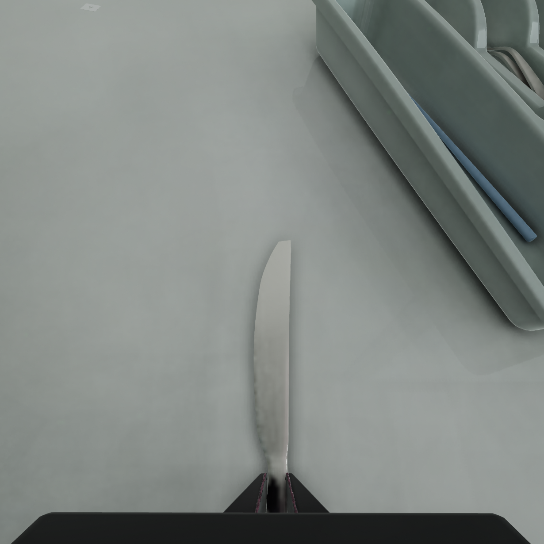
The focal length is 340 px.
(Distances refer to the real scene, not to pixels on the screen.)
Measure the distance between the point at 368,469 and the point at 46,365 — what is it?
169 mm

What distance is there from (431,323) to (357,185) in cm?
11.6

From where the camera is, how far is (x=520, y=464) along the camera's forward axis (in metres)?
0.17

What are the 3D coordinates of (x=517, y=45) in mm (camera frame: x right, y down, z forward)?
(249, -231, 347)

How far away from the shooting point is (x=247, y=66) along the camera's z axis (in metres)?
0.34

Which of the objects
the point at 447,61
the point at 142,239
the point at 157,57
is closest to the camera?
the point at 142,239

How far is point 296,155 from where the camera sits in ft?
0.90

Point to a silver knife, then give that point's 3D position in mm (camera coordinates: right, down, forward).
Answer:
(275, 346), at (2, 36, 166)

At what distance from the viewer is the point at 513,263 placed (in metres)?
0.18

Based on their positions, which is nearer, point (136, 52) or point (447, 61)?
point (447, 61)

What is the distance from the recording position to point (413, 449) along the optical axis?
16.9 centimetres

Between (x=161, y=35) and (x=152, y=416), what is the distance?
370 mm

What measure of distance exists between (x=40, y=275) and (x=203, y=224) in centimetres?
10.1

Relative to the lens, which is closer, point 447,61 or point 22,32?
point 447,61

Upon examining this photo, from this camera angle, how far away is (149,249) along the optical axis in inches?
8.61

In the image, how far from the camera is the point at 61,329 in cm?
18.8

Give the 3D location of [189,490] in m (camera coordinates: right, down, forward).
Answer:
(-0.037, 0.098, 0.154)

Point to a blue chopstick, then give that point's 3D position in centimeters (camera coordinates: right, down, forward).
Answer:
[528, 234], at (17.4, -2.5, 23.2)

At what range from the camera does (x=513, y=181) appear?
0.814 ft
